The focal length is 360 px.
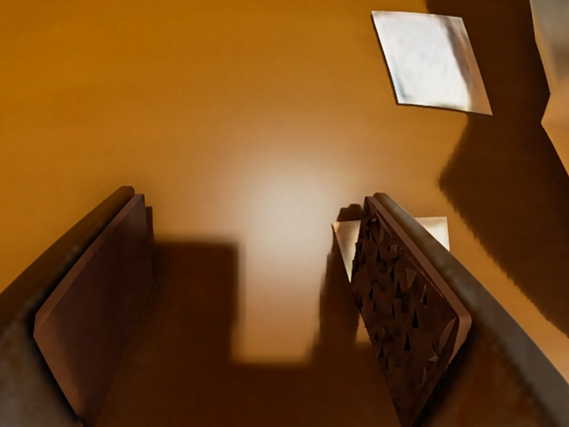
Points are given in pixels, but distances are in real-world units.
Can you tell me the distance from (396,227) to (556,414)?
46mm

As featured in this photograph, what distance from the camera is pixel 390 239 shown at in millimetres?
66

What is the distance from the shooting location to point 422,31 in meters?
0.105

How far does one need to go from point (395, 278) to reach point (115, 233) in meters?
0.052

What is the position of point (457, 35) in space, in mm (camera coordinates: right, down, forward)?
(61, -63, 107)

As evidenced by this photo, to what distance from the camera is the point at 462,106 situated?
10.5 centimetres

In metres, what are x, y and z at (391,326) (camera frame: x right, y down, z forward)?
(0.020, 0.021, 0.063)

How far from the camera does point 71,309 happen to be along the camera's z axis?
0.042 metres

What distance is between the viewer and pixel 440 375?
0.043 m

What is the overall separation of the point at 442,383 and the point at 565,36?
0.105m

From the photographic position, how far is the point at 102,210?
0.210ft

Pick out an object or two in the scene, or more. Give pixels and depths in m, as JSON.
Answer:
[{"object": "desiccant packet", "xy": [437, 54], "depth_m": 0.105}]

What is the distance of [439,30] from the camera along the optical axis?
0.106 meters

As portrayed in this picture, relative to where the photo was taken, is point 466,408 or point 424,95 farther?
point 424,95

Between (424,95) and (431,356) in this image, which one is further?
(424,95)

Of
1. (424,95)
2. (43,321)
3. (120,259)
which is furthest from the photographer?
(424,95)

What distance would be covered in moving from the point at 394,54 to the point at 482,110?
0.114ft

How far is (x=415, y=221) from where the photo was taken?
0.068 metres
